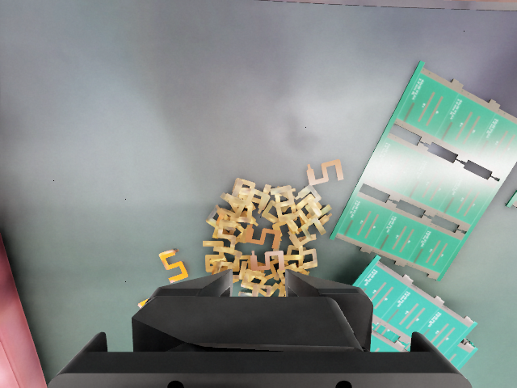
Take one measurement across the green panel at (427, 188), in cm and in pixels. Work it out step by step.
True size: about 14.3 cm
Opposite edges: (392, 259), (475, 96)
Apparent size = sqrt((475 - 392)^2 + (259 - 96)^2) = 183 px
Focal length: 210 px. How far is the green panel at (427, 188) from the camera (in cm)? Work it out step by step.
Distance = focal length * true size / apparent size = 210 * 14.3 / 183 = 16.4 cm
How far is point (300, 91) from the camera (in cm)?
15.6
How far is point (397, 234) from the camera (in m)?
0.182
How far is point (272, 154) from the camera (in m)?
0.165
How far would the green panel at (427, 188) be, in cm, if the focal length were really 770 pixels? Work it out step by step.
Distance = focal length * true size / apparent size = 770 * 14.3 / 183 = 60.2 cm
